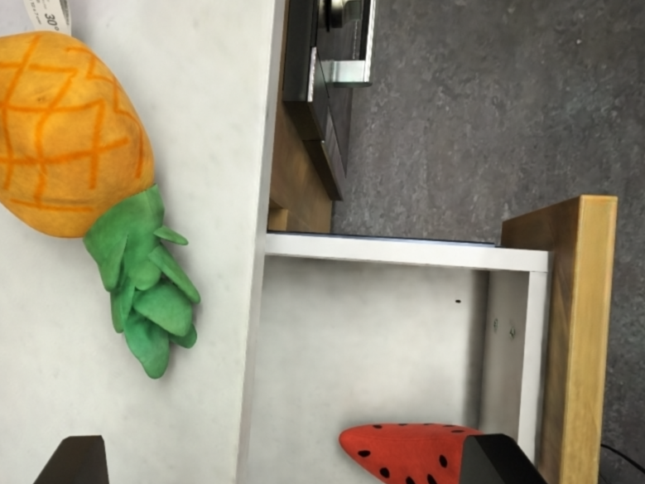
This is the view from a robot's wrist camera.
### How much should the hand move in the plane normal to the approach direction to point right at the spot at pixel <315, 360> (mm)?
36 millimetres to the right; 126 millimetres down

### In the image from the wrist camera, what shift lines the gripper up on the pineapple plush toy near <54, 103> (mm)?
86 millimetres to the left; 71 millimetres up

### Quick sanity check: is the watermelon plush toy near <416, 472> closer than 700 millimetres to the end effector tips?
yes

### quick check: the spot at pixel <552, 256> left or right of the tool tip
right

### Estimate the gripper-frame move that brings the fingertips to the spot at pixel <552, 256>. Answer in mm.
168 millimetres to the right; 11 millimetres down; 204 millimetres forward

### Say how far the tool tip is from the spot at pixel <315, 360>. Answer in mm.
325 millimetres

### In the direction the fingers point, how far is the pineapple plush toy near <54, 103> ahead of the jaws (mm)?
116 millimetres

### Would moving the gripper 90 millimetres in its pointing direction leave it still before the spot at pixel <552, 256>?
yes

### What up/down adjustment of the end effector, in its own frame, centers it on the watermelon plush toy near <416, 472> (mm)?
163 millimetres down

